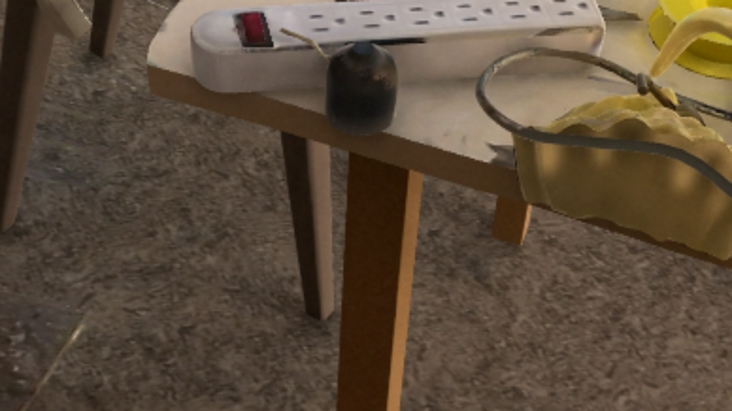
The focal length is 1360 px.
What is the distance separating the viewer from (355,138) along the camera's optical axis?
75.6 cm

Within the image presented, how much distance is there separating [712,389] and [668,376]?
5.1 centimetres

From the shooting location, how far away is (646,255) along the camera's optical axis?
5.634 feet

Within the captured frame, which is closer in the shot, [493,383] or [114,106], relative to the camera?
[493,383]

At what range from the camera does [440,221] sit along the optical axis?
5.693ft

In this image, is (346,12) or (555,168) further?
(346,12)

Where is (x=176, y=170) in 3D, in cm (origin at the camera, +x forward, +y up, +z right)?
(176.1, 4.5, -24.3)

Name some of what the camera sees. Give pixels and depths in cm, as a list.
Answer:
- small black container (372,102): 72.4 cm

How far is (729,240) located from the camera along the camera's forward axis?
0.67 meters

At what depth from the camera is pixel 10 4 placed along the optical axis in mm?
1393

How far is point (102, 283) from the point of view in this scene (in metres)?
1.62

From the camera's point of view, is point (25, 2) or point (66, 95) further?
point (66, 95)

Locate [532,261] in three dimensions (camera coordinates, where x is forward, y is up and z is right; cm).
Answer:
(169.7, -6.9, 20.8)

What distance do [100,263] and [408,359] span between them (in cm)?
38.7

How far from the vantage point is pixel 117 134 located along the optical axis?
1.79 meters

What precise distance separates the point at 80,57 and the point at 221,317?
1.612ft

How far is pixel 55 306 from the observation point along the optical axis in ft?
5.21

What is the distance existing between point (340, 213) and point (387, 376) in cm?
76.4
